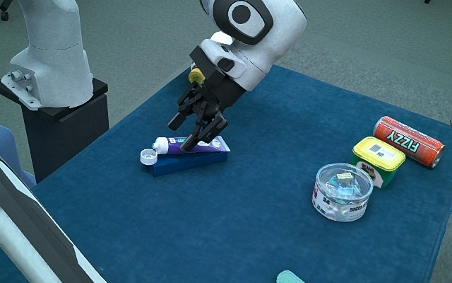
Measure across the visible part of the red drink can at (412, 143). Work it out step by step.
Real span: about 15.5 cm
Opposite edges: (375, 124), (440, 157)
Span in the image = sqrt((440 - 375)^2 + (157 - 124)^2) = 73 px
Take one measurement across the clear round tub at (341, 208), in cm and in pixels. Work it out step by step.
Real span: about 10.2 cm
Opposite edges: (312, 196), (364, 212)
Span in the image = sqrt((364 - 312)^2 + (212 - 196)^2) = 54 px
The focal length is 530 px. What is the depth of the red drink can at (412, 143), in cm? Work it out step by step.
Depth = focal length * real span / span in the image = 530 * 15.5 / 73 = 112.5 cm
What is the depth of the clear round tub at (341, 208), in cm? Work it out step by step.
Depth = focal length * real span / span in the image = 530 * 10.2 / 54 = 100.1 cm
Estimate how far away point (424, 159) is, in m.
1.125
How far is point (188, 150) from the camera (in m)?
1.021
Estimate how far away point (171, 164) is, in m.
1.055
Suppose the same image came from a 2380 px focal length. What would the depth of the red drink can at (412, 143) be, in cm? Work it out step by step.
Depth = focal length * real span / span in the image = 2380 * 15.5 / 73 = 505.3 cm
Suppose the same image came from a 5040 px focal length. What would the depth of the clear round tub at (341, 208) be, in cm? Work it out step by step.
Depth = focal length * real span / span in the image = 5040 * 10.2 / 54 = 952.0 cm
